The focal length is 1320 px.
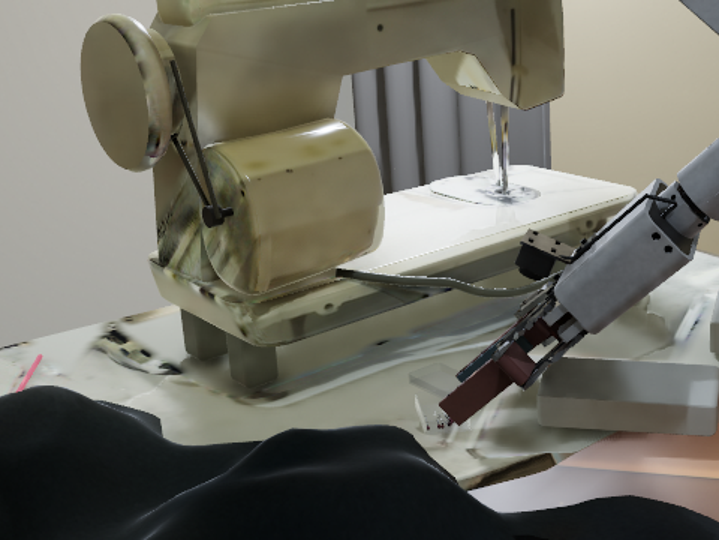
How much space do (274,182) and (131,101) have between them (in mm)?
112

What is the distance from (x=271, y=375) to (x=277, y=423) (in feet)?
0.229

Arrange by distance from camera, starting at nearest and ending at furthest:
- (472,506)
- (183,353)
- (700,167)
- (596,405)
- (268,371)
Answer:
(472,506) → (700,167) → (596,405) → (268,371) → (183,353)

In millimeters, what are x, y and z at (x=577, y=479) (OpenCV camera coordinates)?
(141, 135, 848)

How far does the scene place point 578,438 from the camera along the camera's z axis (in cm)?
90.0

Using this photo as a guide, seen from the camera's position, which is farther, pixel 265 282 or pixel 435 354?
pixel 435 354

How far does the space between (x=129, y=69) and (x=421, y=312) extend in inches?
14.54

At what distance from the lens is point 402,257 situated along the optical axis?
1006mm

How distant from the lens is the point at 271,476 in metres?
0.771

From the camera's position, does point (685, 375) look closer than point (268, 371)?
Yes

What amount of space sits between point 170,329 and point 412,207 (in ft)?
0.775

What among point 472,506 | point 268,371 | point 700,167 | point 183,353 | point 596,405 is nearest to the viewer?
point 472,506

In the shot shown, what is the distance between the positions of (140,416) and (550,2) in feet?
1.556

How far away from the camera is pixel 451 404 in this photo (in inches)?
35.31

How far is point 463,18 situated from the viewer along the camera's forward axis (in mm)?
1034

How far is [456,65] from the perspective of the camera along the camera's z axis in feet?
3.563

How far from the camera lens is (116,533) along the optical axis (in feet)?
2.601

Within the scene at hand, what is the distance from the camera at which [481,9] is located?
3.421 ft

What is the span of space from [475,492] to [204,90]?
1.083 feet

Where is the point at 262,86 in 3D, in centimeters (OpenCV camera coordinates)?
(-6.9, -13.1, 94.0)

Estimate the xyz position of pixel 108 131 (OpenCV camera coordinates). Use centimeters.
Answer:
(-17.9, -9.9, 94.2)

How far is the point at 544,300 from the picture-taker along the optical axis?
863 millimetres

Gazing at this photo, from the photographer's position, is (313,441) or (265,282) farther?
(265,282)
